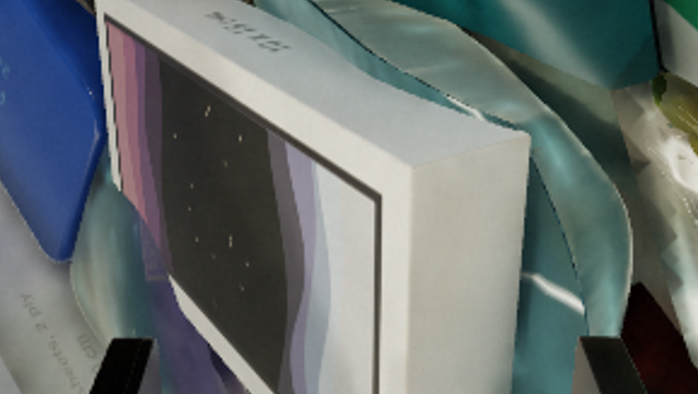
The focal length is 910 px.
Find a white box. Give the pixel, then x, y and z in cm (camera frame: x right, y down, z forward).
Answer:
(356,250), at (0.1, 1.1, 18.9)

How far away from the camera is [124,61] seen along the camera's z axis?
287 millimetres

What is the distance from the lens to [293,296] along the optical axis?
0.220 meters

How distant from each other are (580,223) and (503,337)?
2.9cm

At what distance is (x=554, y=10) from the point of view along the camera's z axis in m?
0.184

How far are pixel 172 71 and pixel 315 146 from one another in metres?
0.077

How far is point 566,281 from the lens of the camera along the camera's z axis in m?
0.186

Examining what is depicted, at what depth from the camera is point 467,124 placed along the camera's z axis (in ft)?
0.599

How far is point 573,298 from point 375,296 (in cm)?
4.0

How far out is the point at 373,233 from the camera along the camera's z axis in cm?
18.1

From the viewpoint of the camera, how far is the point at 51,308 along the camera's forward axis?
1.282ft

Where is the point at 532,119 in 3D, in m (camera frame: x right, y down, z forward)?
(0.038, -0.016, 0.190)

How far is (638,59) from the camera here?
0.176 metres

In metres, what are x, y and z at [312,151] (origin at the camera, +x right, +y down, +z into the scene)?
(-0.008, -0.010, 0.194)
